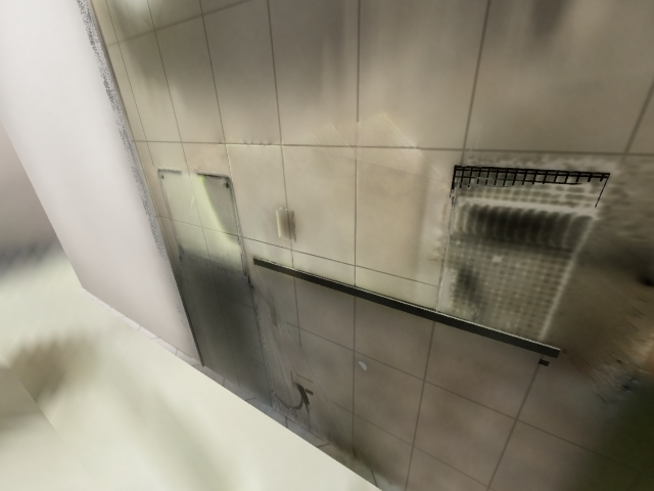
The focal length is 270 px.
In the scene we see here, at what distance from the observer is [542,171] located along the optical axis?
546mm

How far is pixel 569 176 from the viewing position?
0.531 metres

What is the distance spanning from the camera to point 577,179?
0.527m

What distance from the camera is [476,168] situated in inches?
23.66

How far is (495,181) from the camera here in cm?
59.9

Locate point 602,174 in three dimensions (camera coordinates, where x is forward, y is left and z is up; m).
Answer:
(0.504, -0.505, 0.130)

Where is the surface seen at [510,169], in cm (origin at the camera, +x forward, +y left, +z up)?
(57.1, -38.1, 15.8)

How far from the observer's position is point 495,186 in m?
0.603

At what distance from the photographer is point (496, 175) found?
0.592 meters

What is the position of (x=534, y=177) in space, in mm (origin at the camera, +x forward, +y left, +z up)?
(560, -423, 138)

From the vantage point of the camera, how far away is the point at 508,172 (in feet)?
1.899

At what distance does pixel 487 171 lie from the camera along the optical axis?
59.7cm

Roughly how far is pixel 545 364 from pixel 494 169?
1.676 ft
